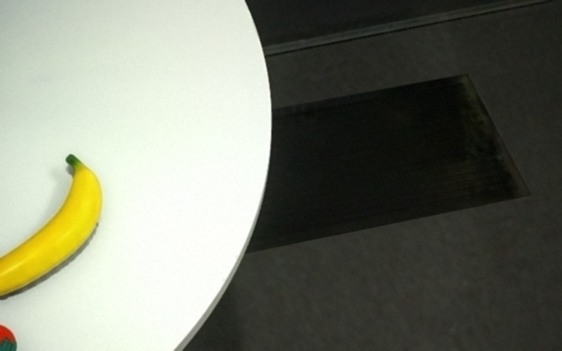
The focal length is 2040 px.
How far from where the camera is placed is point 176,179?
1.942 m

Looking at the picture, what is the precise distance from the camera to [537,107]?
3085 millimetres

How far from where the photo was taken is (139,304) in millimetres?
1841

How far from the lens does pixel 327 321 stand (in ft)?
9.116

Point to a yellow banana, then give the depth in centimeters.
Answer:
[82,223], 185.2 centimeters

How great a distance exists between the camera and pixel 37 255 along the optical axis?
1.823 metres

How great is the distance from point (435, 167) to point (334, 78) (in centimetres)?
22.1

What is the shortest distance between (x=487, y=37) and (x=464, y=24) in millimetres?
43

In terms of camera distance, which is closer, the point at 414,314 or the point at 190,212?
the point at 190,212

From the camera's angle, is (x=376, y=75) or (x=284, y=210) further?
(x=376, y=75)

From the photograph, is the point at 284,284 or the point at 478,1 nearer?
the point at 284,284

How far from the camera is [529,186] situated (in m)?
2.979

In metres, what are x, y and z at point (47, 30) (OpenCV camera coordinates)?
(-0.235, -0.146, 2.051)

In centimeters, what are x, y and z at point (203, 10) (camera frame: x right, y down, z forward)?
(-8.0, -17.0, 209.3)

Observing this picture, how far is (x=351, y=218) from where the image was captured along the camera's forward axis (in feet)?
9.512

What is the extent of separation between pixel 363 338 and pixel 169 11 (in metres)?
0.816

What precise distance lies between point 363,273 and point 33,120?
95.7cm

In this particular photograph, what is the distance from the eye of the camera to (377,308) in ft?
9.195
